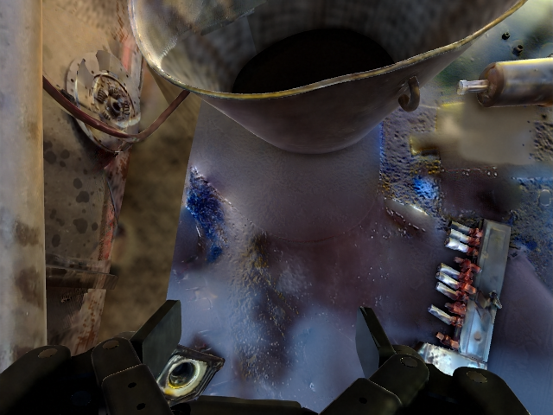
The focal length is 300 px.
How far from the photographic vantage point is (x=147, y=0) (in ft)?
1.142

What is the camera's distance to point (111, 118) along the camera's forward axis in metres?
0.964

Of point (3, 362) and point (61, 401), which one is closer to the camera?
point (61, 401)

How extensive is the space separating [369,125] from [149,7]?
12.04 inches

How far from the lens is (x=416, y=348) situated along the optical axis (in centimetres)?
44.9

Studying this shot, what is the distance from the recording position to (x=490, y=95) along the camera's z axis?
21.01 inches

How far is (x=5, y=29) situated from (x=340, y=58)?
460 mm

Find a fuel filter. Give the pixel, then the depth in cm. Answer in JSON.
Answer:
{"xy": [512, 79], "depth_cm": 50.5}

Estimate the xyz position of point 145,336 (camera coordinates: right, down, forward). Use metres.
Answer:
(-0.050, 0.049, 0.116)

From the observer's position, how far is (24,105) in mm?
336

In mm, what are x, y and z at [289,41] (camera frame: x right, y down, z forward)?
(23, -298, 548)

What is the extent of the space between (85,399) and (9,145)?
33.9cm

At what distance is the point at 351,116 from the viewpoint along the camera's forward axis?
0.350 m

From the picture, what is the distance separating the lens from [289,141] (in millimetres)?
438

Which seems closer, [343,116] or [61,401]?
[61,401]

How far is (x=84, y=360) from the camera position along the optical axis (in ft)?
0.347

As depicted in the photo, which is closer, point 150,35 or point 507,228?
point 150,35

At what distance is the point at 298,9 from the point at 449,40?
0.826ft
